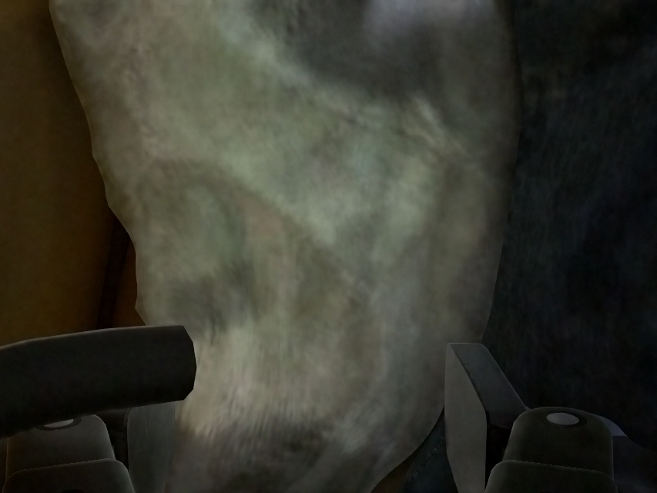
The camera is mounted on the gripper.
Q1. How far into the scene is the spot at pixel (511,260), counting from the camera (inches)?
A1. 6.4 inches.

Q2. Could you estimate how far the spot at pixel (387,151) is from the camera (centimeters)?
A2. 19.0 centimeters.

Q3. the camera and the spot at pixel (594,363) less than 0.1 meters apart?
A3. No.

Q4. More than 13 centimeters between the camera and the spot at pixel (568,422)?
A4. No.

